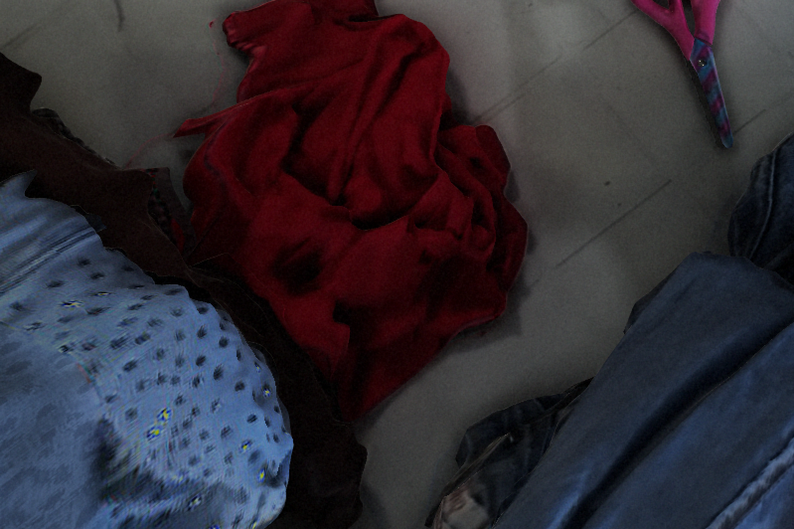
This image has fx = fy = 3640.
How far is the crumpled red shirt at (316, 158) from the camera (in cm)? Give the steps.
Real size ~ 21.6 cm
Edges: (222, 30), (451, 340)
Apparent size = sqrt((451 - 222)**2 + (340 - 30)**2) = 385 px
Depth = focal length * real size / apparent size = 3640 * 21.6 / 385 = 204.2 cm
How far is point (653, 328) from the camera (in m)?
1.878
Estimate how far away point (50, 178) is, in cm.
188.8
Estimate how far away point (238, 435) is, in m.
1.818
